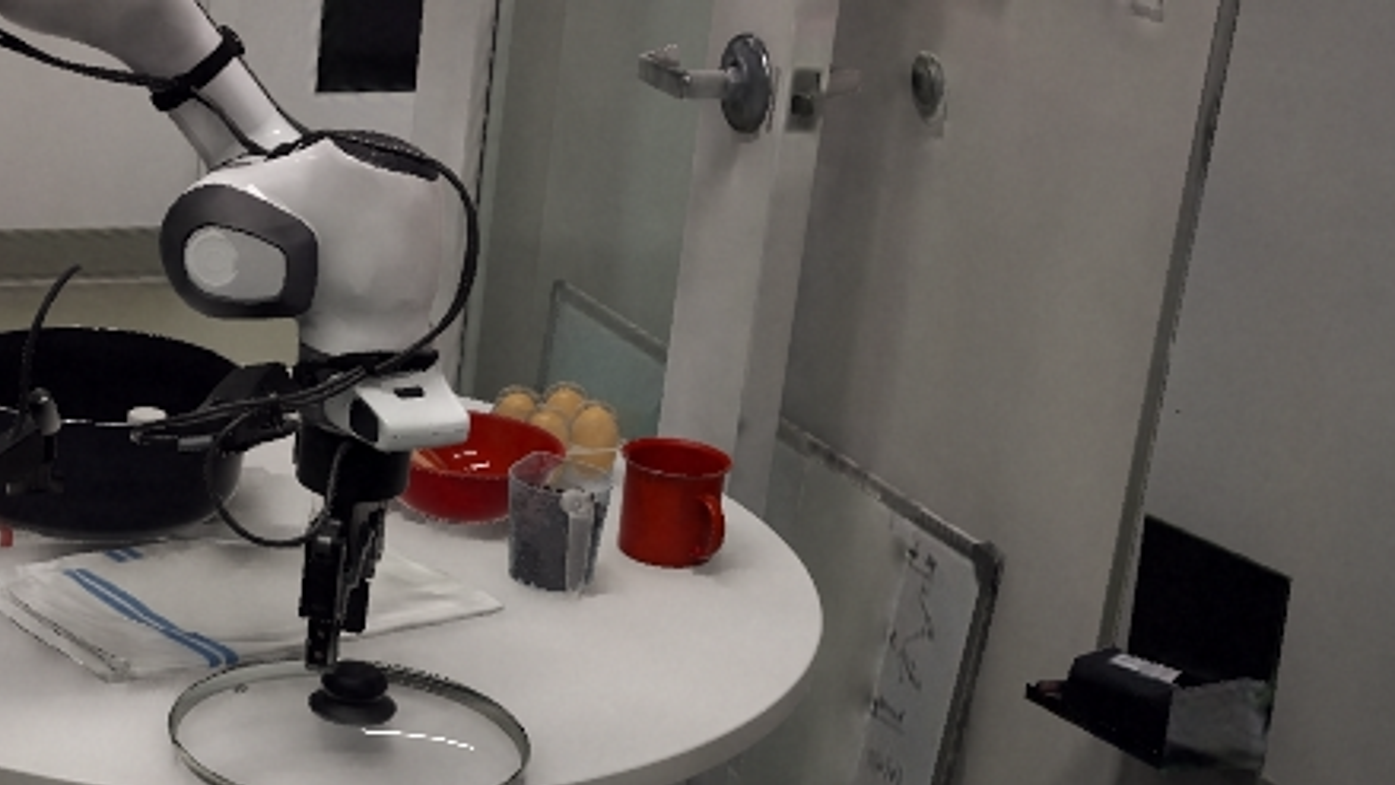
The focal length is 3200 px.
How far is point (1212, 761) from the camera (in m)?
2.611
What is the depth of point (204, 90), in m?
2.098
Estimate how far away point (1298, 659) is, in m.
2.585
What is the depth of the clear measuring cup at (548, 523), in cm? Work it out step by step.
Actual size: about 7.2 cm
Edge pixels: (508, 515), (600, 535)
Size in pixels = sqrt((600 - 508)^2 + (535 - 515)^2) = 94 px
Depth = focal length * actual size / size in pixels = 3200 * 7.2 / 94 = 245.1 cm
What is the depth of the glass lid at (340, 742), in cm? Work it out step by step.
Actual size: about 24.4 cm
Edge pixels: (171, 742), (530, 742)
Size in pixels = 530 - 171 = 359 px
Depth = focal length * actual size / size in pixels = 3200 * 24.4 / 359 = 217.5 cm
